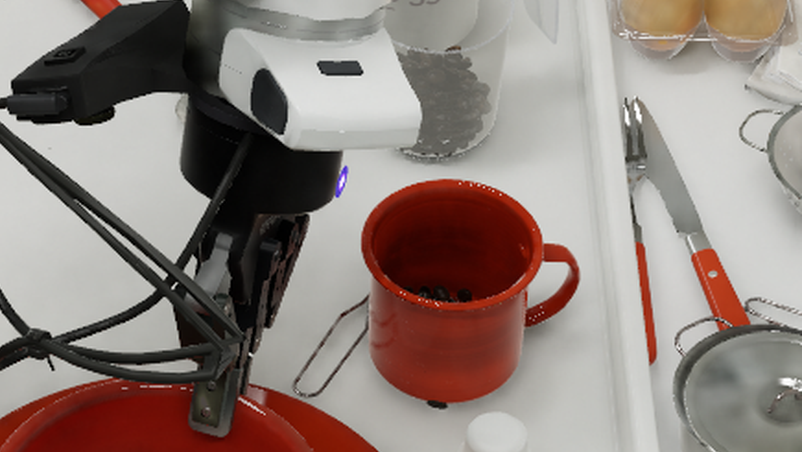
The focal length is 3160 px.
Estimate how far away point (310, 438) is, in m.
1.564
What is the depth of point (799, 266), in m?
1.694
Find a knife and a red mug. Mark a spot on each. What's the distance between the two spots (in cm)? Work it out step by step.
Knife: at (673, 187), depth ≈ 172.8 cm
Red mug: at (430, 216), depth ≈ 161.9 cm
Difference across the image ≈ 13.8 cm
Depth difference = 172.8 - 161.9 = 10.9 cm
Total distance = √(difference across the image² + depth difference²) = √(13.8² + 10.9²) = 17.6 cm
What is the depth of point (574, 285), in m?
1.619
